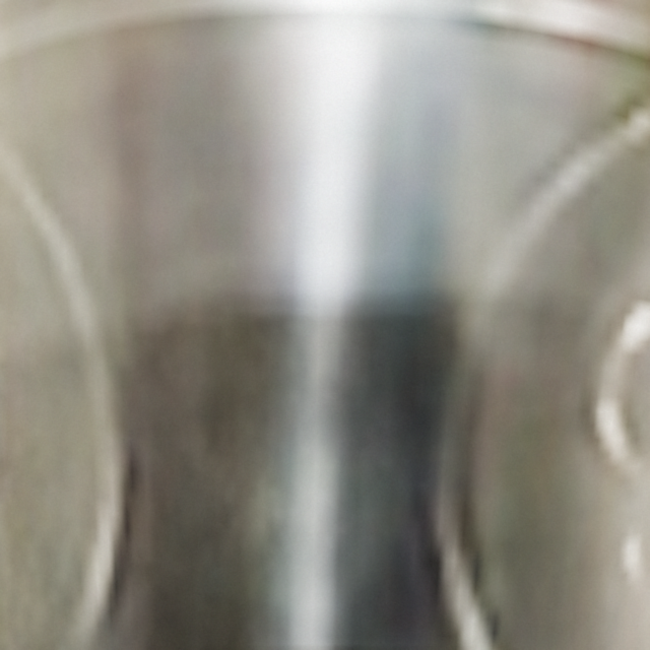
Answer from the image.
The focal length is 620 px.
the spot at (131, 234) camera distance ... 3.8 cm
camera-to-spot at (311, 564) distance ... 3.7 cm
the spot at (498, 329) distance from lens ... 3.8 cm
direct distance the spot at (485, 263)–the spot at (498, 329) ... 0.4 cm
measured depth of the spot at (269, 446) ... 3.7 cm
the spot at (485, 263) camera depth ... 3.7 cm
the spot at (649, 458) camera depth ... 4.3 cm
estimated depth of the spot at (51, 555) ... 4.3 cm
